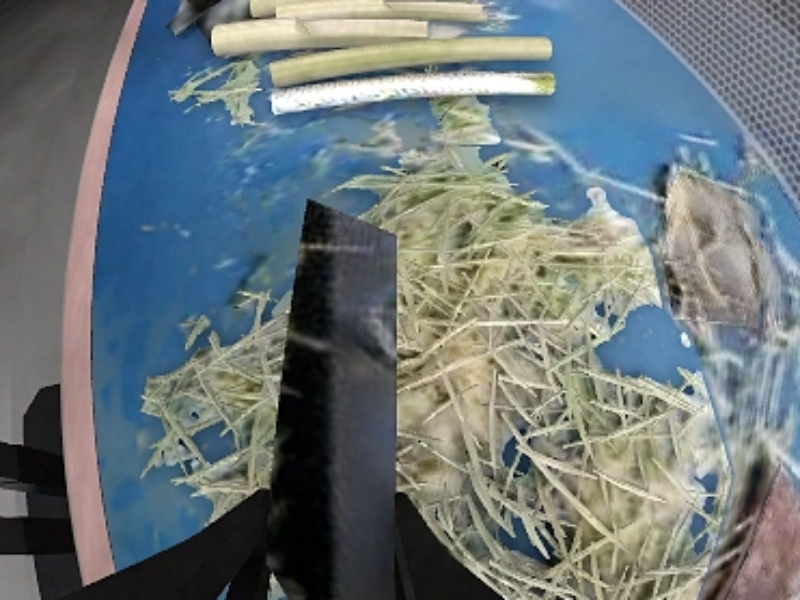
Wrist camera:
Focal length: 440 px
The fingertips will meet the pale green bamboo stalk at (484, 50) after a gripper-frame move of 9.7 cm right, 19.2 cm up and 26.7 cm forward.
